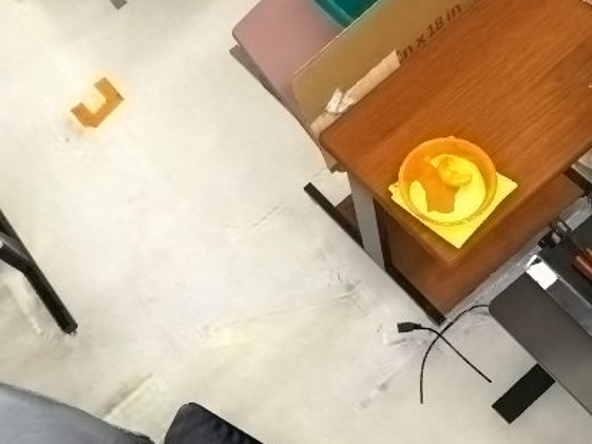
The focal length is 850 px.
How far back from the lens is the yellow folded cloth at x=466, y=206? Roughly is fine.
It's 1.5 meters away.
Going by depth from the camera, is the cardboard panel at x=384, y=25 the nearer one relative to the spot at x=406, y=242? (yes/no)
Yes
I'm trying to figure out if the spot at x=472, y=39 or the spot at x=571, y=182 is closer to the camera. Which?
Going with the spot at x=472, y=39.
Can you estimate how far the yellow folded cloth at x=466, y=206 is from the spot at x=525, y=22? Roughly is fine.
Looks like 0.4 meters.
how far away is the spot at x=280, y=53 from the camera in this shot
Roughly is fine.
Estimated at 1.8 meters.
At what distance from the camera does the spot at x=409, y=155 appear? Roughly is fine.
Approximately 1.5 meters.
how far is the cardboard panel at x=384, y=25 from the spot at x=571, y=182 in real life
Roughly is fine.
0.9 meters
